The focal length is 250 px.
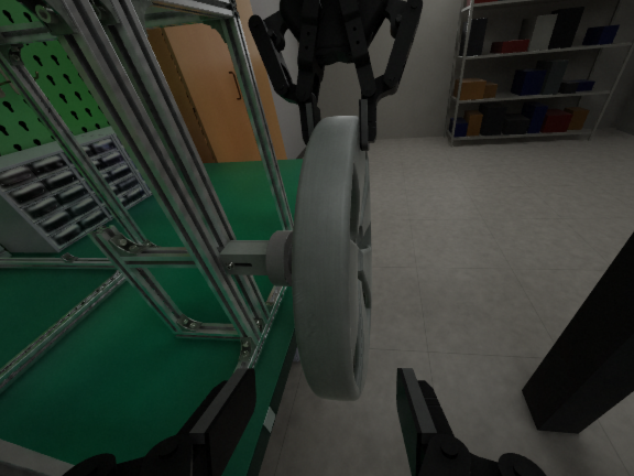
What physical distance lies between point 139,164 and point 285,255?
151mm

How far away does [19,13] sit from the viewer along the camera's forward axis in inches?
34.50

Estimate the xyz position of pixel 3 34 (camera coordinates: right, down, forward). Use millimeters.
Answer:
(-447, -299, 456)

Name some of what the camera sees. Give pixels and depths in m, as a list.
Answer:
- gray wheel [336, 333]: 0.157 m

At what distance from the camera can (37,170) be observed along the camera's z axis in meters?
0.768

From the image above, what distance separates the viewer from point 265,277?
0.568 metres

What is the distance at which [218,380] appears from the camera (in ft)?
1.311

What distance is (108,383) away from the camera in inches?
17.20

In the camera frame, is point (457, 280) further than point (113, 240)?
Yes

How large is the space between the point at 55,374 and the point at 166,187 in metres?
0.434

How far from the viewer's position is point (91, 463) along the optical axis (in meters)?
0.081

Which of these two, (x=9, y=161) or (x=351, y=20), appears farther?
(x=9, y=161)

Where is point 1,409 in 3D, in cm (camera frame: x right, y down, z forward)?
(-44.0, 24.6, 44.2)

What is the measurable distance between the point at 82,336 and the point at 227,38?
56.1cm

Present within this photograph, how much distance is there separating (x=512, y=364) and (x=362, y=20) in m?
1.405

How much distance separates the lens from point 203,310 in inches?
20.63

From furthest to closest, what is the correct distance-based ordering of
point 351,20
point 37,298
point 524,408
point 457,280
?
point 457,280
point 524,408
point 37,298
point 351,20

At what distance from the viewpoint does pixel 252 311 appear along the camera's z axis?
16.62 inches
